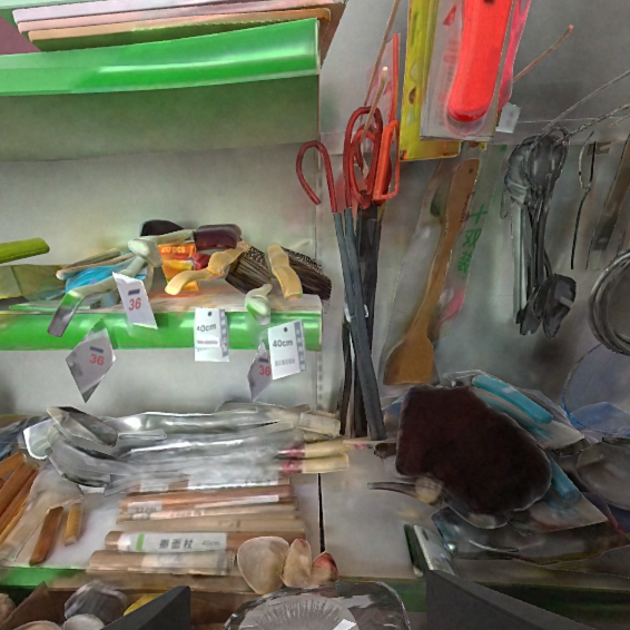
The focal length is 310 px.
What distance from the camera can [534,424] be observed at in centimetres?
45.8

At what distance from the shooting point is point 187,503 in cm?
45.0

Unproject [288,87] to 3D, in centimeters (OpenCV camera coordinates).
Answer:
(-3.3, -23.4, 35.8)

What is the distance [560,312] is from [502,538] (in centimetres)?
33.8

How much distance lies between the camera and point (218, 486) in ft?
1.57

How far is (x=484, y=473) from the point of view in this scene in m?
0.39

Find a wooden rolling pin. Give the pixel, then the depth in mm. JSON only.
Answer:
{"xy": [291, 501], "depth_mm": 472}

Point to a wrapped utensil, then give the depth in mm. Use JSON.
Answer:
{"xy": [105, 437], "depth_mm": 445}

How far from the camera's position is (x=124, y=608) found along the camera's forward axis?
33.7 centimetres

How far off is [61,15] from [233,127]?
8.27 inches

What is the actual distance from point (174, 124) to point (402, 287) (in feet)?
1.39

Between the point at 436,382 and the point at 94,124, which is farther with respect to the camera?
the point at 436,382

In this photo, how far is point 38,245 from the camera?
382 millimetres

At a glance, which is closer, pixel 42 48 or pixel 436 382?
pixel 42 48

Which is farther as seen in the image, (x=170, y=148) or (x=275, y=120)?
(x=170, y=148)

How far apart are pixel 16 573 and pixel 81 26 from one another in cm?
66.8

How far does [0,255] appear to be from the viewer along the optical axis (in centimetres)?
34.0

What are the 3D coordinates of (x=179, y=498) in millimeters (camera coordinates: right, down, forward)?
(-225, 304, 452)

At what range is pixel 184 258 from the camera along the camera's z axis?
408mm

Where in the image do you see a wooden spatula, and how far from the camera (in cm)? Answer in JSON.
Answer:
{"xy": [415, 297], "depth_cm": 57.0}
